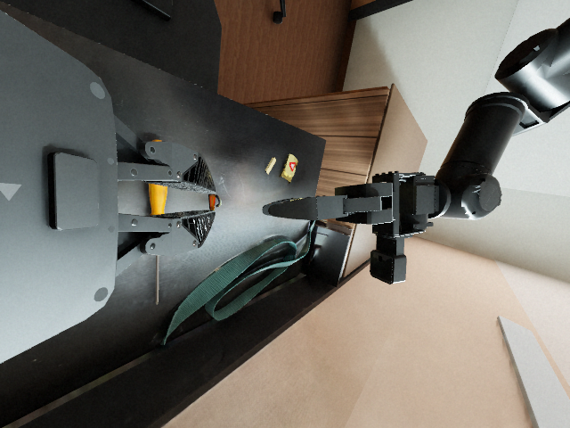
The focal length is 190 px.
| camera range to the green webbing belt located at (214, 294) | 0.346 m |
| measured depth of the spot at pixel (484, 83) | 1.120 m |
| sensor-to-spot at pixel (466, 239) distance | 1.230 m |
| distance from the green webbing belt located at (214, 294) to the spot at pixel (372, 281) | 0.546 m |
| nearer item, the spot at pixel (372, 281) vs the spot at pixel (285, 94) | The spot at pixel (372, 281) |
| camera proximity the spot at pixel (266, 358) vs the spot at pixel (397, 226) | The spot at pixel (397, 226) |
